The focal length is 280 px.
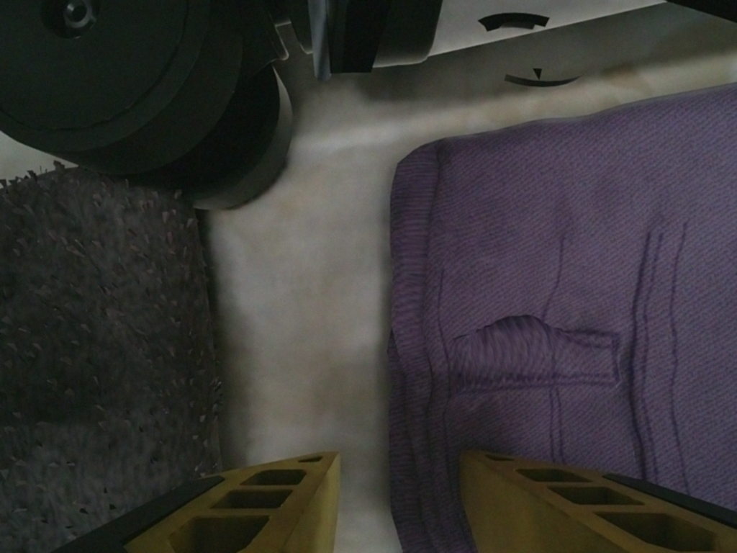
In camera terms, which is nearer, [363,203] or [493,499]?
[493,499]

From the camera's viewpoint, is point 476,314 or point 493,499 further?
point 476,314

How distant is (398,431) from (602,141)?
0.106 metres

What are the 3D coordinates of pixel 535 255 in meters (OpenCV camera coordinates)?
(0.049, -0.006, 0.082)

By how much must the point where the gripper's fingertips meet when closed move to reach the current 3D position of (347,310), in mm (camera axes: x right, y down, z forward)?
(-17, -46, 13)

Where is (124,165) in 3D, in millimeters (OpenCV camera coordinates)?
(-53, -24, 60)

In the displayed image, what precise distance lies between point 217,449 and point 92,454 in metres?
0.029

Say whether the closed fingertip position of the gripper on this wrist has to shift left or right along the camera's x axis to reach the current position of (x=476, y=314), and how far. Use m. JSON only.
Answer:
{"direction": "right", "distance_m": 0.023}

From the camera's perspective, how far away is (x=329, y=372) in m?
0.097

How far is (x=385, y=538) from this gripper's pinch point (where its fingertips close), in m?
0.037

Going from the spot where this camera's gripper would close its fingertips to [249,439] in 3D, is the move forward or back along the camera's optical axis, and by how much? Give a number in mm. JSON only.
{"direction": "forward", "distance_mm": 18}

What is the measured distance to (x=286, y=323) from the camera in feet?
0.321

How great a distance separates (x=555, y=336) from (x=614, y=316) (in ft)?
0.056

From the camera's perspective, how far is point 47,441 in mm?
73

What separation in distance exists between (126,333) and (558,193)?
0.416ft

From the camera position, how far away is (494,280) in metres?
0.083

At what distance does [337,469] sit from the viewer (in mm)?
77

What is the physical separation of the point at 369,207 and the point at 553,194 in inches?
2.17

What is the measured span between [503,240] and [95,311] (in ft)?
0.379

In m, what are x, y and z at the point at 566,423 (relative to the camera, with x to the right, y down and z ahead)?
(0.059, 0.044, 0.083)

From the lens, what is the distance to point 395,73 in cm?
9.2

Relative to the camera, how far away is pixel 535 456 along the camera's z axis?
0.274 feet

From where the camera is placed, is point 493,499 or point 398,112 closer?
point 493,499

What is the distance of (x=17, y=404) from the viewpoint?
73mm

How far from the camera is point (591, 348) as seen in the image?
0.081 meters
